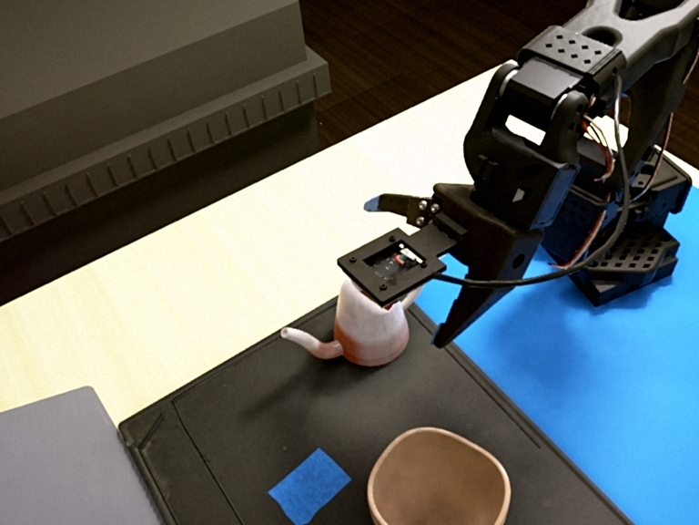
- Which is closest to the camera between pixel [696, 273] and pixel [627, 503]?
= pixel [627, 503]
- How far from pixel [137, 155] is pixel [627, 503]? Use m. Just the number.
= 0.538
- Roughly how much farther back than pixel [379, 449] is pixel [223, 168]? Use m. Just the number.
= 0.291
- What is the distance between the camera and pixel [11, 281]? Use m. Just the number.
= 0.716
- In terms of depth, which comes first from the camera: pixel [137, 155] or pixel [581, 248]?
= pixel [581, 248]
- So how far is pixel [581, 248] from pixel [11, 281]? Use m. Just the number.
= 0.574
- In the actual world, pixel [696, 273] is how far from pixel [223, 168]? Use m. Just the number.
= 0.504
